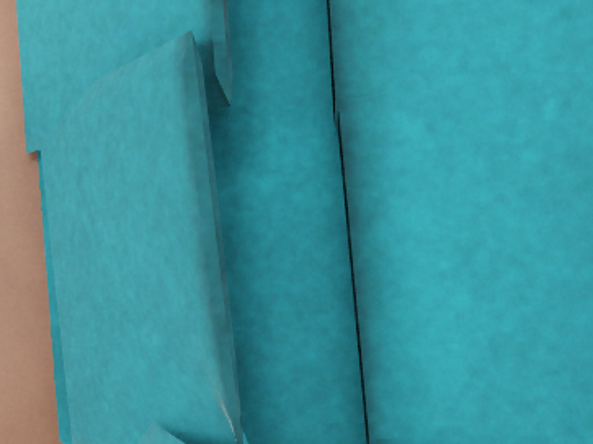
What's the depth of the point at <131, 43> in this frame (cm)?
=> 18.7 cm
How far is the point at <312, 340> from where the picture was taken (cm)?
=> 20.3 cm
Distance of the point at <240, 314> from the lens (cm)?
=> 20.8 cm
